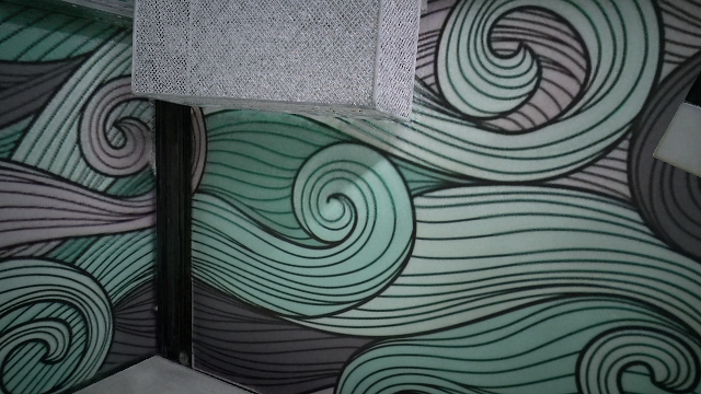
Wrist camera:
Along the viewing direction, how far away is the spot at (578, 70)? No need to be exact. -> 37 centimetres
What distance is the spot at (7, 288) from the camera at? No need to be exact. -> 45 centimetres
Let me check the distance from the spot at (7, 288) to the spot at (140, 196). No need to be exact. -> 16 centimetres
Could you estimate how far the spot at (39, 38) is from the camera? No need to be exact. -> 45 centimetres
